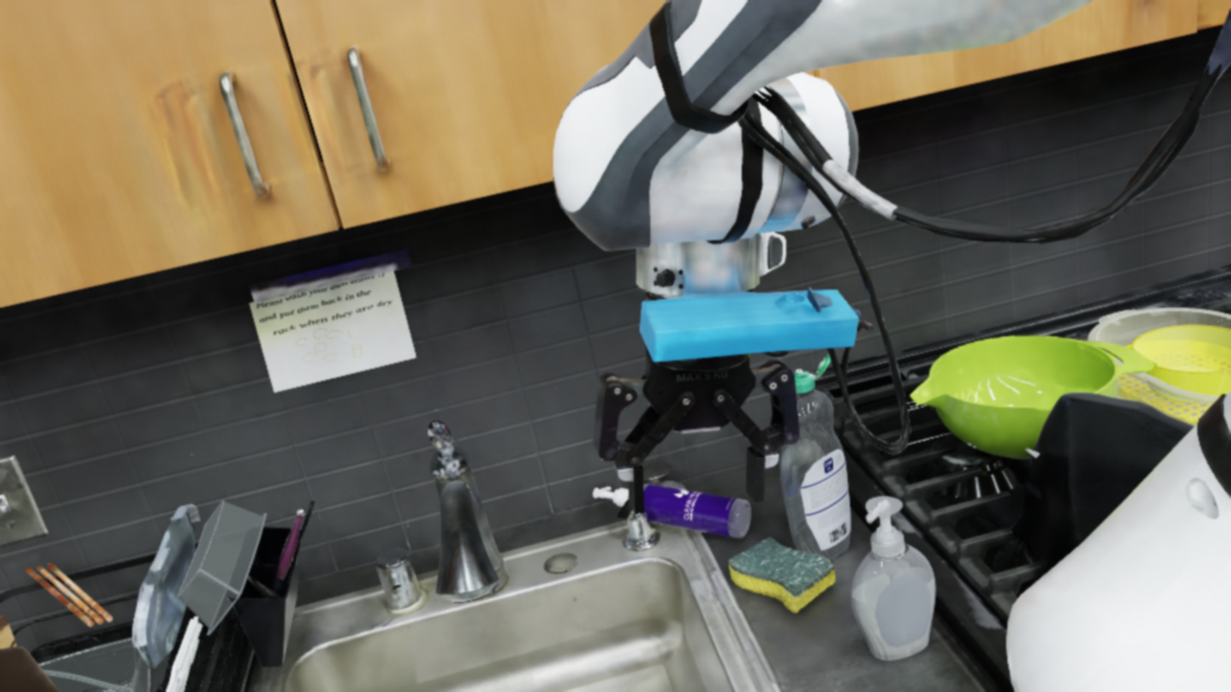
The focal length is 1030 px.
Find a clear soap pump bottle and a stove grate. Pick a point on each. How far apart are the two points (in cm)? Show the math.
Clear soap pump bottle: at (892, 633), depth ~ 99.1 cm
Stove grate: at (1005, 583), depth ~ 93.2 cm
Gap in the image plane ~ 10.7 cm
Depth gap = 99.1 - 93.2 = 5.9 cm
Distance = sqrt(gap in the image plane**2 + depth gap**2) = sqrt(10.7**2 + 5.9**2) = 12.2 cm
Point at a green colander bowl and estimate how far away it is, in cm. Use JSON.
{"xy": [989, 395], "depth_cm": 118.4}
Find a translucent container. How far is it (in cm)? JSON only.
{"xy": [153, 625], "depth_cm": 107.0}
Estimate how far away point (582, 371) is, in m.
1.329
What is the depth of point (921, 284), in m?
1.373
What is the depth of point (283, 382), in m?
1.261
